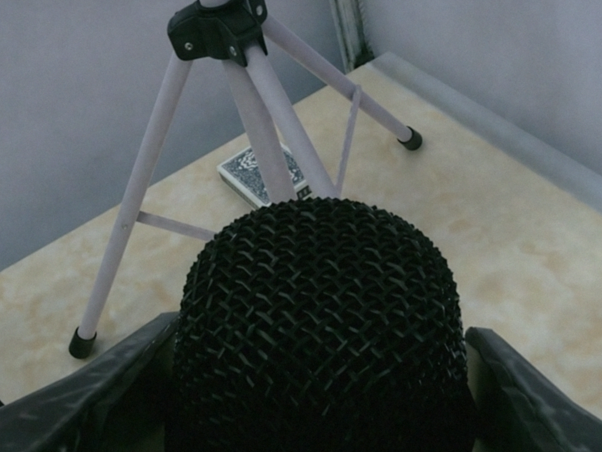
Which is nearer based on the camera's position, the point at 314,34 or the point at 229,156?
the point at 229,156

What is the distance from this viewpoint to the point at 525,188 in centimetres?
67.0

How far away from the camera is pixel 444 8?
0.730m

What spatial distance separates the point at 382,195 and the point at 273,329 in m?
0.614

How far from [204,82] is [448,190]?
0.308 meters

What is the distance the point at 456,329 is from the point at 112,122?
2.452ft

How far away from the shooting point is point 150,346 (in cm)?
12.0

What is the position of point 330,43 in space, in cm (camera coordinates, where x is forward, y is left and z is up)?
(90.7, -3.5, 21.4)

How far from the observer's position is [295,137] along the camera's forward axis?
442 millimetres

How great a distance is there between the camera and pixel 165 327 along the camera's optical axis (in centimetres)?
13.1

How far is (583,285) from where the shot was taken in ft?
1.922

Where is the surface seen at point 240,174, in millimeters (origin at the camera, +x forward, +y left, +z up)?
(741, 58, 49)

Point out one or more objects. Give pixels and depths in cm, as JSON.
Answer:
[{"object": "music stand", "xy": [220, 17], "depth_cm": 43.1}, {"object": "black microphone", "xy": [354, 353], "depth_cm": 9.5}]

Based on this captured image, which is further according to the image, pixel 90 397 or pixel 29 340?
pixel 29 340

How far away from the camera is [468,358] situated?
135 millimetres

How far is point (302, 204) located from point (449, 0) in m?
0.648

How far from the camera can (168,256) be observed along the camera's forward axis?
713 mm
